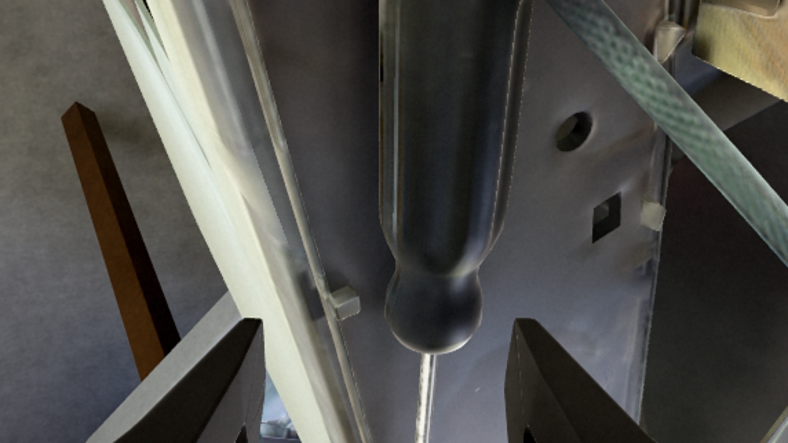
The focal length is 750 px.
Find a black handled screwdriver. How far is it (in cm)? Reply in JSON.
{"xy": [455, 125], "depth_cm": 12.8}
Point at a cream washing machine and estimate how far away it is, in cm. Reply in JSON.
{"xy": [215, 107], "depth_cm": 14.1}
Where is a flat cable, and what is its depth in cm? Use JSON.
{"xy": [770, 211], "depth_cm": 10.9}
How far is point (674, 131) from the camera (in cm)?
10.6
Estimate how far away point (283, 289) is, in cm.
17.8
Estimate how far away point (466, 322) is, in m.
0.158
